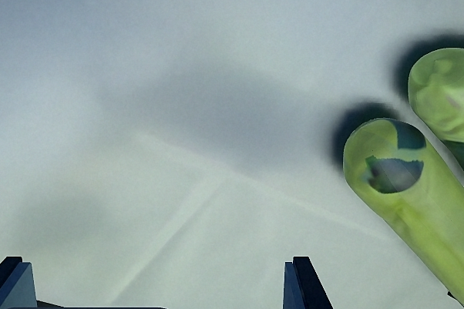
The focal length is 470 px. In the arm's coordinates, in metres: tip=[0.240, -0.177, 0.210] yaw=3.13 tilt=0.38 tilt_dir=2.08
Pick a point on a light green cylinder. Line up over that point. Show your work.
Light green cylinder: pixel (426, 203)
Going straight down, the gripper lands at: (132, 70)
Gap right in the picture ≈ 0.157 m
Gap up in the picture ≈ -0.075 m
Picture right, in the arm's axes = (cos(yaw), sin(yaw)) = (cos(3.13), sin(3.13)) = (-1.000, 0.012)
Picture up, in the arm's axes = (-sin(yaw), cos(yaw)) = (-0.012, -1.000)
Move = gap right · picture right + gap up · picture up = 0.157 · (-1.000, 0.012) + (-0.075) · (-0.012, -1.000) = (-0.156, 0.077) m
Target = tip + move = (0.240, -0.177) + (-0.156, 0.077) = (0.084, -0.100) m
Length of the move = √((-0.156)² + 0.077²) = 0.174 m
Lined up before moving (within 0.02 m)? 0.174 ≥ 0.02, so no
